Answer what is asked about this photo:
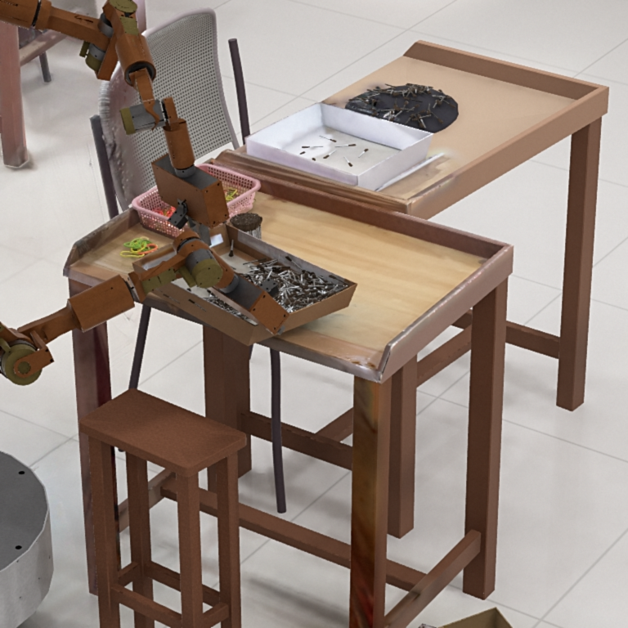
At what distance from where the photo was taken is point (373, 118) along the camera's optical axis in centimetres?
474.9

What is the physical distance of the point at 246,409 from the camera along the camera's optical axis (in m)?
4.985

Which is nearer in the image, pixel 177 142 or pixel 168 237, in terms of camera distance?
pixel 177 142

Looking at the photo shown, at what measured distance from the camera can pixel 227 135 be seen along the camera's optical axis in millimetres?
5147

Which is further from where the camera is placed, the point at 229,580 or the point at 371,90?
the point at 371,90

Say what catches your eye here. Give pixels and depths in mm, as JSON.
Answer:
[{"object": "pink plastic basket", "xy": [257, 186], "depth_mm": 4500}, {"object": "white box", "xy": [410, 142], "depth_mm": 4721}]

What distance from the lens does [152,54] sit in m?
4.888

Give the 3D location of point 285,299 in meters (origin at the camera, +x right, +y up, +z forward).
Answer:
(-0.049, 0.025, 4.055)

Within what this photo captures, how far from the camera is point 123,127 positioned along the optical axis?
4.872 meters

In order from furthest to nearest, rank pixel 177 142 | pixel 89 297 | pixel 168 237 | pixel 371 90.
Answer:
pixel 371 90, pixel 168 237, pixel 177 142, pixel 89 297

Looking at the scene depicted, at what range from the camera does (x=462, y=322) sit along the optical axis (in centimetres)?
536.9

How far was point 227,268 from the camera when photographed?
3.823 m

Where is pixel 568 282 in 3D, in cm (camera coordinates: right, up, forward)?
(56.4, 7.0, 513.0)

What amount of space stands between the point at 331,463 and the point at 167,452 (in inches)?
33.13

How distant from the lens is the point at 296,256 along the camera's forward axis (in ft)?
13.672

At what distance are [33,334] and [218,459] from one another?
57.3cm

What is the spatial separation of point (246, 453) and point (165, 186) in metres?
0.996

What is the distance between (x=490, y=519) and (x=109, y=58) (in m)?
1.170
